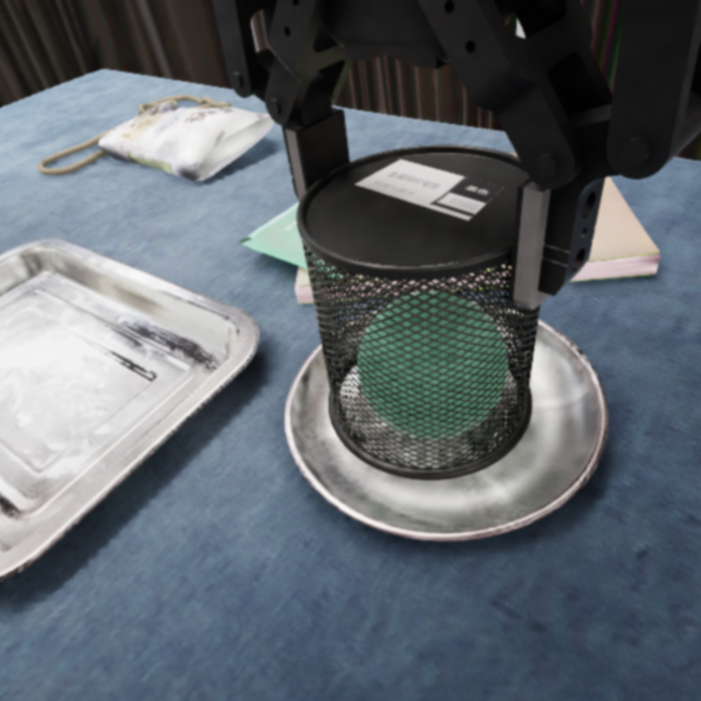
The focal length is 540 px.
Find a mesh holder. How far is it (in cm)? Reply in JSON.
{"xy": [409, 228], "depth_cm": 16.5}
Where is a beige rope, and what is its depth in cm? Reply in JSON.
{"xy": [64, 171], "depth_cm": 54.2}
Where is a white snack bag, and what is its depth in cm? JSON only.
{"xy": [187, 138], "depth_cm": 47.5}
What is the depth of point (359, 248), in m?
0.160
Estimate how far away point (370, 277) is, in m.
0.152
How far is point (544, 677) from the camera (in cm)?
16.9
